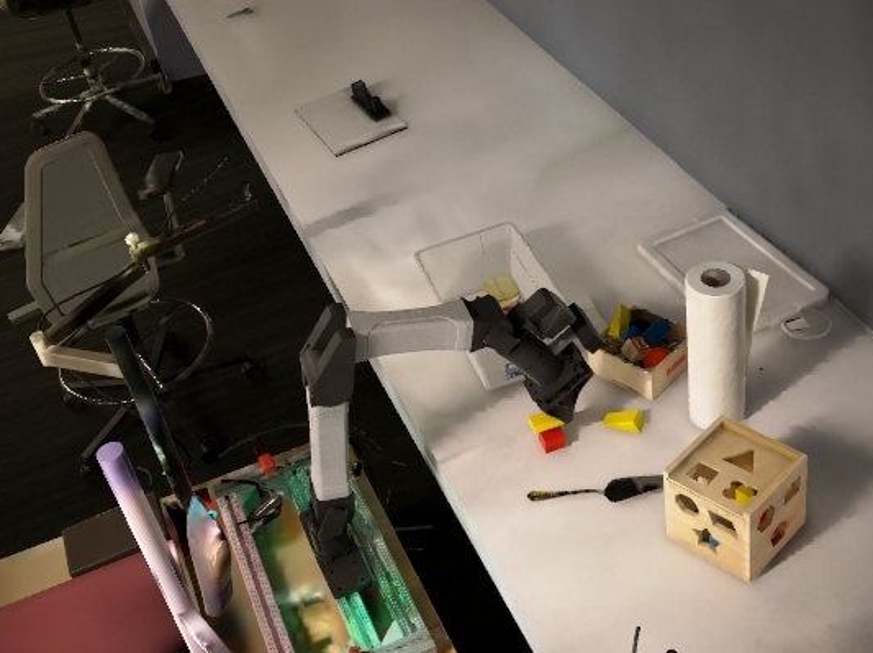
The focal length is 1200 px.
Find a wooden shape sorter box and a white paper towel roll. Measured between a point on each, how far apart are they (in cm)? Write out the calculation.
Wooden shape sorter box: at (780, 486), depth ≈ 163.9 cm
White paper towel roll: at (710, 326), depth ≈ 178.6 cm
Gap in the image plane ≈ 22.5 cm
Depth gap = 178.6 - 163.9 = 14.7 cm
Straight-line distance = √(gap in the image plane² + depth gap²) = √(22.5² + 14.7²) = 26.9 cm
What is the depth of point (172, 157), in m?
3.486
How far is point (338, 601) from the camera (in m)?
1.927
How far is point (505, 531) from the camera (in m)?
1.856
